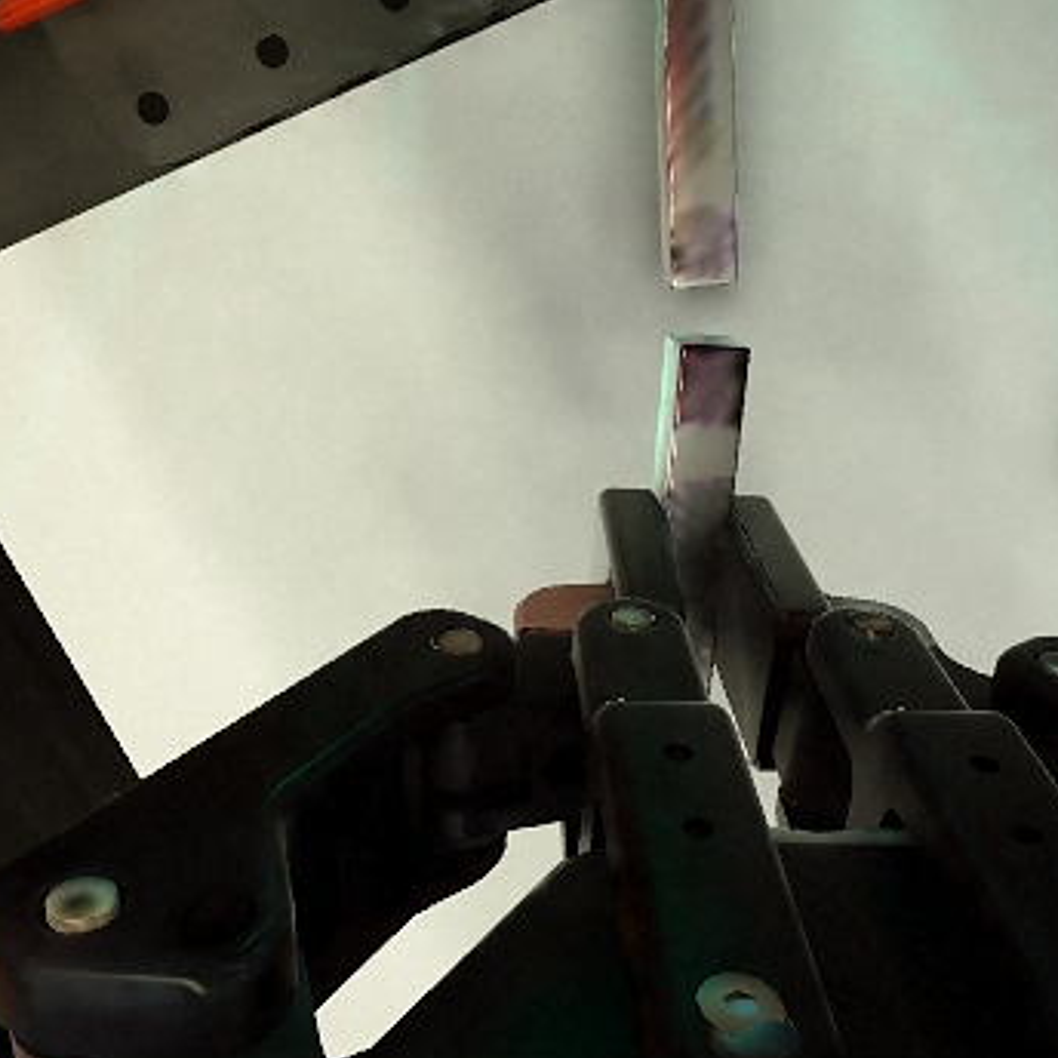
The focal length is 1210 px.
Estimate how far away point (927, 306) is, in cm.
24.9
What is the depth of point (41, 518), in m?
0.257
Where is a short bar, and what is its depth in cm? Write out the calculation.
Position in the image: (699, 1)
Edge pixels: (658, 131), (734, 128)
Size in the image = √((734 - 658)² + (131 - 128)²) = 76 px
Physical size ≈ 1.4 cm
Distance from the camera = focal length · physical size / size in the image = 1210 · 1.4 / 76 = 22.3 cm
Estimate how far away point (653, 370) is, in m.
0.251
